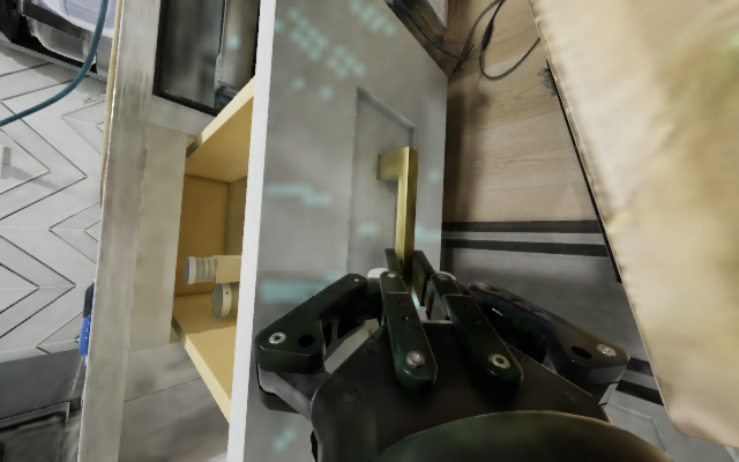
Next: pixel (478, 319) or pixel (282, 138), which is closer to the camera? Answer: pixel (478, 319)
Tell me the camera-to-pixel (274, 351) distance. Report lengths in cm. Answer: about 7.5 cm
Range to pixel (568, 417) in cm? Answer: about 3.8 cm
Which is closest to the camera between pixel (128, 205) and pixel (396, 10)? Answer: pixel (128, 205)
